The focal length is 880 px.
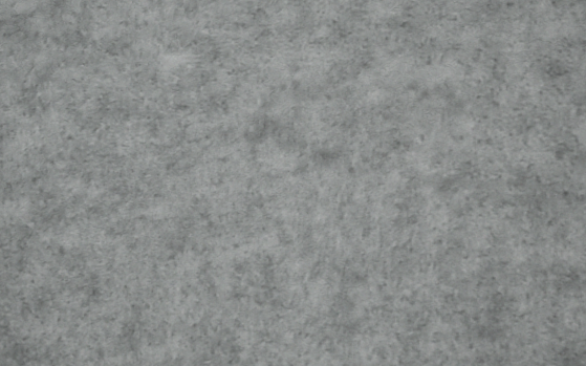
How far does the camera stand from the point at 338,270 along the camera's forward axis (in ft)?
1.253

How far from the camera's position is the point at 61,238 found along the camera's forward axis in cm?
40.9

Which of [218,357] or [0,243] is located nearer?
[218,357]

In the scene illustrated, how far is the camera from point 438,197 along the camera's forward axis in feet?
1.245

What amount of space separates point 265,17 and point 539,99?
131 millimetres

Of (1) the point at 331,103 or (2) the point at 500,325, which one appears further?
(1) the point at 331,103

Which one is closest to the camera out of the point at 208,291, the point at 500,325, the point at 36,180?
the point at 500,325

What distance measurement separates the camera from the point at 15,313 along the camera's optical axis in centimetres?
40.7

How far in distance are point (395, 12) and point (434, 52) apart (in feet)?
0.088

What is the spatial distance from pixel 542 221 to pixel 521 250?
15 mm

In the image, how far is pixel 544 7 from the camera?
38.6cm

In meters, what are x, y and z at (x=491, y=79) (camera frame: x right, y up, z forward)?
(0.088, 0.046, 0.385)

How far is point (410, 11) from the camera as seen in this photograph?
39.8cm

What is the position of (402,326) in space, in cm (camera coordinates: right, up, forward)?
(4.6, -6.1, 37.2)

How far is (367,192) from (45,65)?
170 millimetres

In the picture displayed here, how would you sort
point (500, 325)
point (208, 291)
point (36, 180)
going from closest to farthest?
1. point (500, 325)
2. point (208, 291)
3. point (36, 180)

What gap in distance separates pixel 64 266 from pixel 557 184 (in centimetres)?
22.3

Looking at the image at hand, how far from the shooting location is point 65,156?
1.368 ft

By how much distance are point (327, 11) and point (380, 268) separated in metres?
0.122

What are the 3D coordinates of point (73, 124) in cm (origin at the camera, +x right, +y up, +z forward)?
(-10.4, 2.8, 42.0)

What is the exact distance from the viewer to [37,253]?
41.0cm

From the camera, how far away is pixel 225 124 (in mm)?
405
